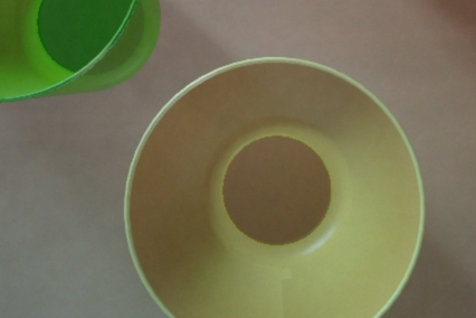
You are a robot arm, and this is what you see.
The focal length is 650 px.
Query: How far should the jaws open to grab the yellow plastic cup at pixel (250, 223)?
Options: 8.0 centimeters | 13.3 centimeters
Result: 8.0 centimeters
